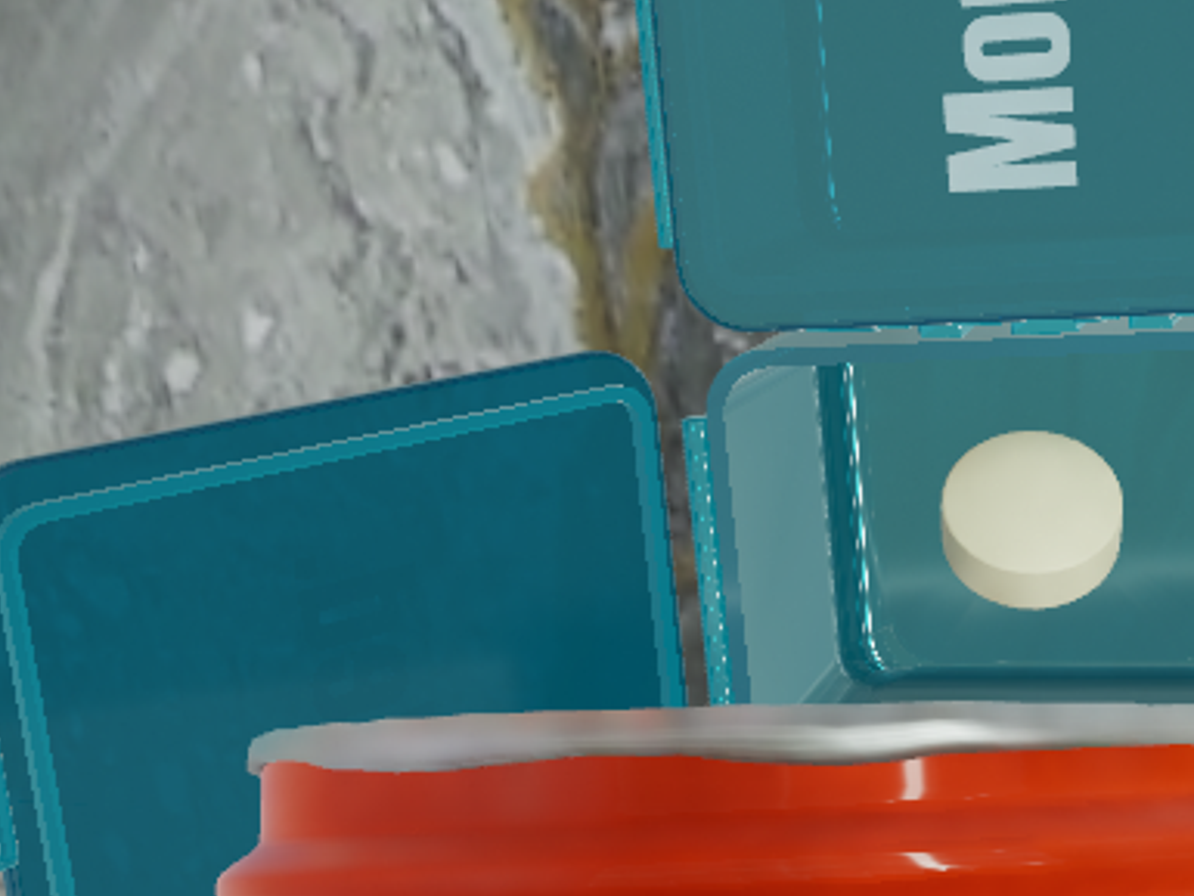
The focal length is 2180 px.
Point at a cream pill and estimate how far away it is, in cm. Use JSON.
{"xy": [997, 519], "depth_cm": 12.9}
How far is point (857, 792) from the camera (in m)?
0.06
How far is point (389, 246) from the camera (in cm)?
14.8
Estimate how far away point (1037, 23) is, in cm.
11.0
